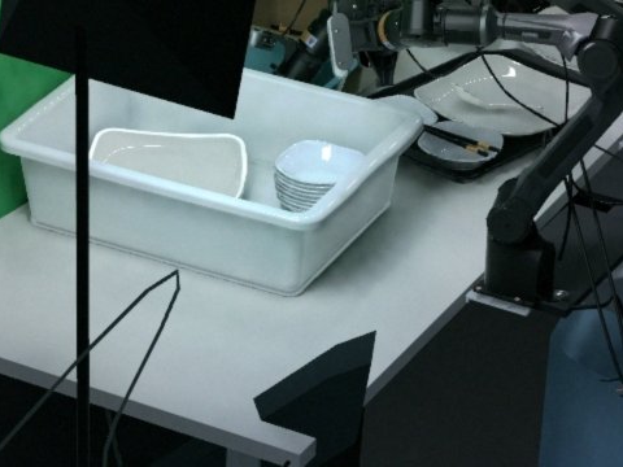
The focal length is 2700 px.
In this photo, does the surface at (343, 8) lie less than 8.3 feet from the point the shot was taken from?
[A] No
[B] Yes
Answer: A
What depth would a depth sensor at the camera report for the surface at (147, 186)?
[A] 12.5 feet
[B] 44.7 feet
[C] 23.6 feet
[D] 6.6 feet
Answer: A
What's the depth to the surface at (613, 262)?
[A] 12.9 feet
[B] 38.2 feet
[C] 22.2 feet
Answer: A
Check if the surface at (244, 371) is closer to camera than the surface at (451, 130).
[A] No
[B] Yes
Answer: B
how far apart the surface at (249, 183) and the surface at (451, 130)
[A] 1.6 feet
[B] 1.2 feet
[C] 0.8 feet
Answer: B
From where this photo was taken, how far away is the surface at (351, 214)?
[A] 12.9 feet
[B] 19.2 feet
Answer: A
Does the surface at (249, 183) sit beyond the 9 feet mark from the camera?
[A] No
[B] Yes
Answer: B
